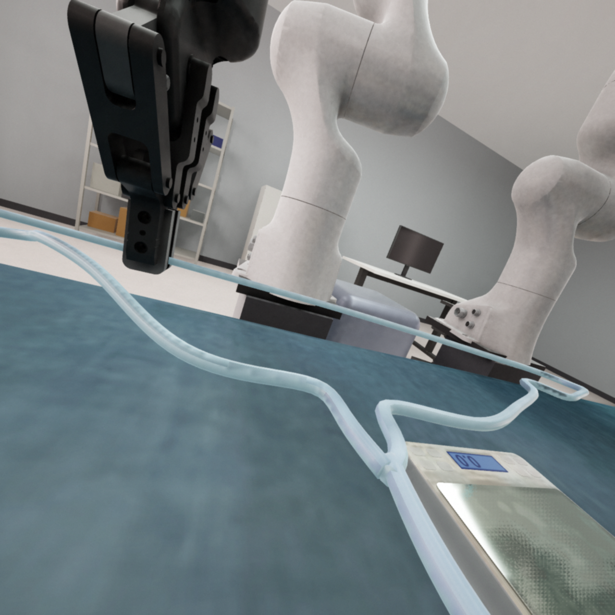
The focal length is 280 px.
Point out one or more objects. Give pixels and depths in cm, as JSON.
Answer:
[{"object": "light blue clothes hanger", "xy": [436, 560], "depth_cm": 4.0}]

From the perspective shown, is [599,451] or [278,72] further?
[278,72]

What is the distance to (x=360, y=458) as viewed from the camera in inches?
6.49

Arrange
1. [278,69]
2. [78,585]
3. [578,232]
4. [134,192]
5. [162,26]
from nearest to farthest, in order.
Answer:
1. [78,585]
2. [162,26]
3. [134,192]
4. [278,69]
5. [578,232]

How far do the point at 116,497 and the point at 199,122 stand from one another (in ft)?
0.55

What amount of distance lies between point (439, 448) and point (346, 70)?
17.13 inches

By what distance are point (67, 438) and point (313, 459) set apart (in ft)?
0.37

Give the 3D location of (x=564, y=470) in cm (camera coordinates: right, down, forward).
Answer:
(21.4, 13.6, 23.5)

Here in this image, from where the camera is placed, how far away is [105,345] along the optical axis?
0.18 meters

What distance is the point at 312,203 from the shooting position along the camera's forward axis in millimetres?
400

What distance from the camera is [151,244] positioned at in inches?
5.96

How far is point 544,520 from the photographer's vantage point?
0.460 feet

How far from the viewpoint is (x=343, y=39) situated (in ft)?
1.15

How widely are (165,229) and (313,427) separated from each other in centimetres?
14.6

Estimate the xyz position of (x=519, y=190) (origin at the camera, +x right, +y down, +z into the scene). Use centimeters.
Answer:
(40.7, -22.6, 54.2)

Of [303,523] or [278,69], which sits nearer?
[303,523]

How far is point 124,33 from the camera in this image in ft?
0.29

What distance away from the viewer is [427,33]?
1.187 ft
